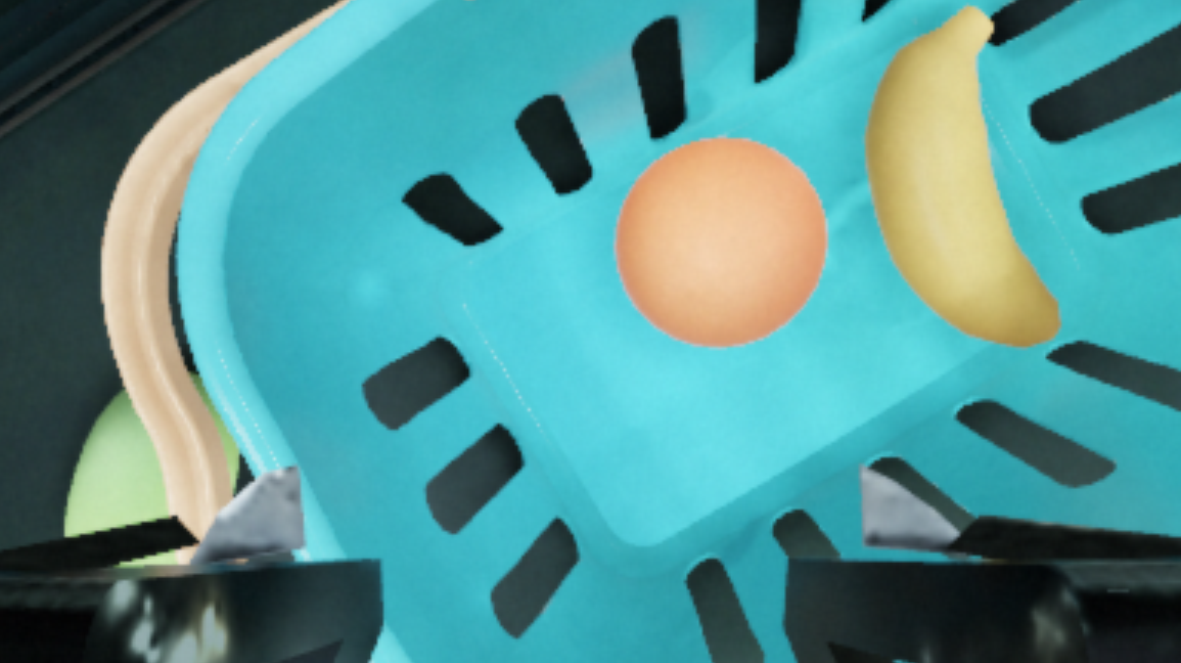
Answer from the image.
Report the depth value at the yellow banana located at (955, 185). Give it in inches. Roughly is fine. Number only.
11
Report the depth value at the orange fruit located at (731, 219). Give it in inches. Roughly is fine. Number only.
11
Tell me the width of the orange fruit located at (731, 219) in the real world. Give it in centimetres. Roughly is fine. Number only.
6
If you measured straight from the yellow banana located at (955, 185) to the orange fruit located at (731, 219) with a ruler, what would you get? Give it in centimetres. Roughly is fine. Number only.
7
